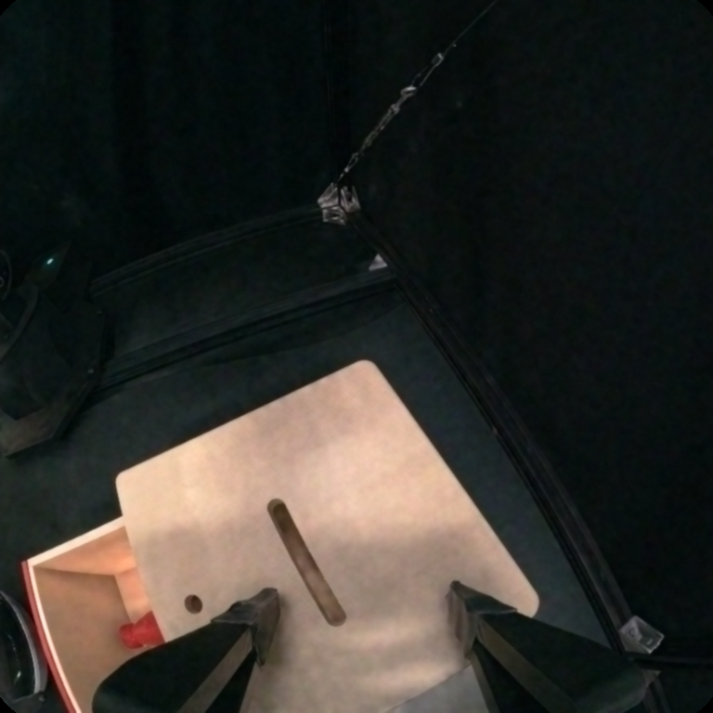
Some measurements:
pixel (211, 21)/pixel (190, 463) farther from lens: Pixel (211, 21)
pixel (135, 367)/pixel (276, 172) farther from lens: Pixel (276, 172)
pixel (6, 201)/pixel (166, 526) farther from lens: Pixel (6, 201)
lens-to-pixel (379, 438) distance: 0.148 m
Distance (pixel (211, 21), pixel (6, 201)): 0.342 m
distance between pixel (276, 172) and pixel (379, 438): 0.378 m
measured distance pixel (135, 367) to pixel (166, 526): 0.218 m
